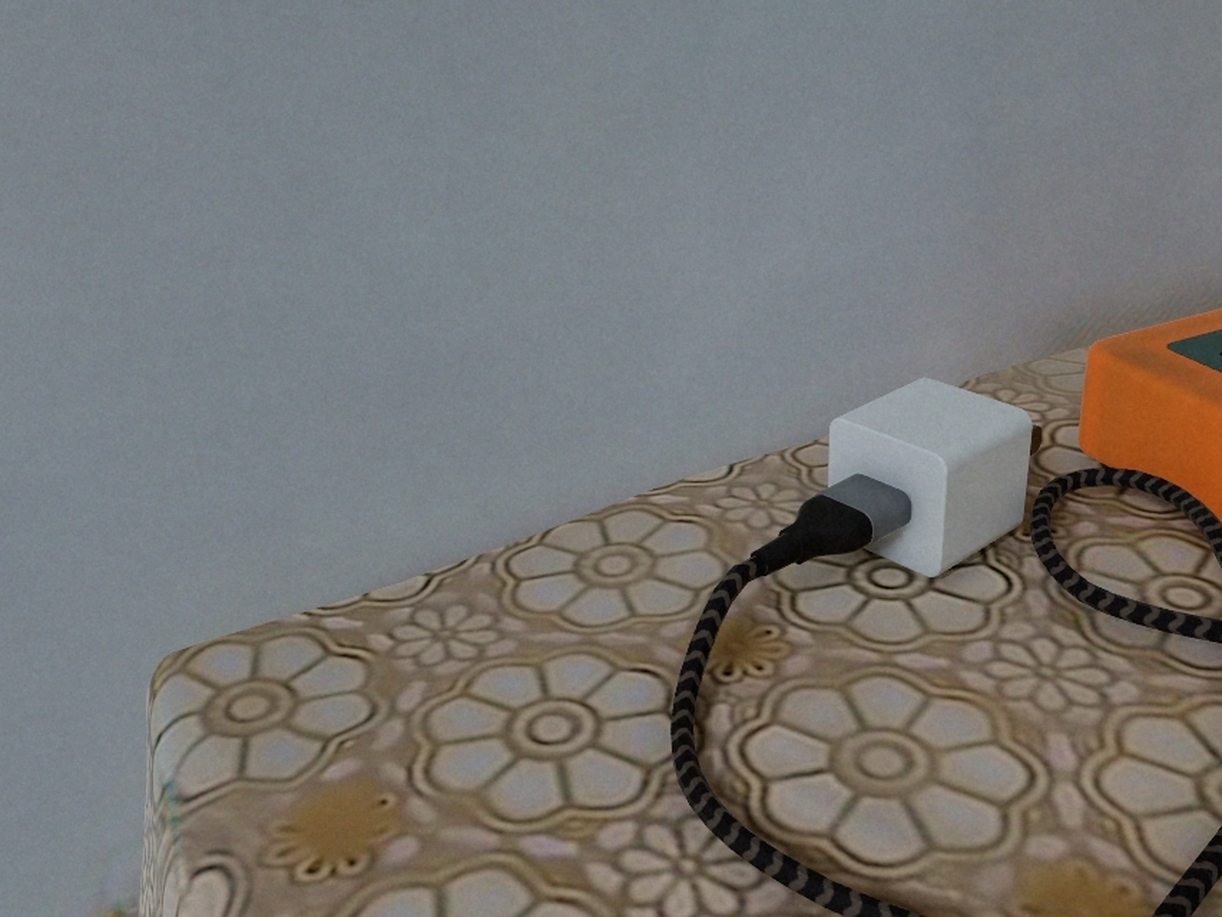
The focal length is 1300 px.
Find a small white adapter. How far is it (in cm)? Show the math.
Position in the image: (903, 456)
Opposite edges: (896, 562), (897, 389)
Span in the image = √((897 − 896)² + (562 − 389)²) = 173 px
Physical span ≈ 3.6 cm
Distance from the camera = focal length × physical span ÷ span in the image = 1300 × 3.6 ÷ 173 = 27.1 cm
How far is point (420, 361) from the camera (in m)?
0.282
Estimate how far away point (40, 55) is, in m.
0.223
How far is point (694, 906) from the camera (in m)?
0.184
